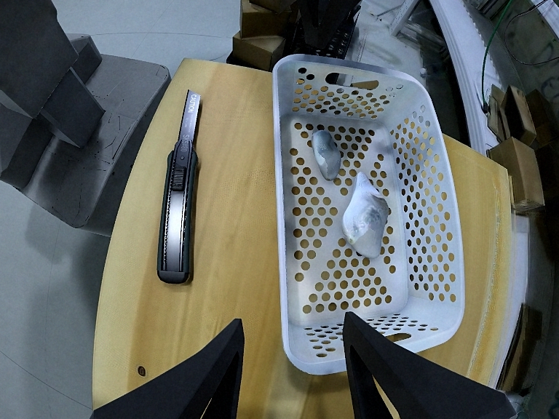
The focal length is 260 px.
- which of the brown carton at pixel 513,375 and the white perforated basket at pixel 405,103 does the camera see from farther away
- the brown carton
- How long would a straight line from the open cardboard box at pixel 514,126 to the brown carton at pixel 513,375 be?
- around 25.7 in
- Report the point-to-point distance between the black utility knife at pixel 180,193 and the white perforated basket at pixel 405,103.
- around 11.0 in
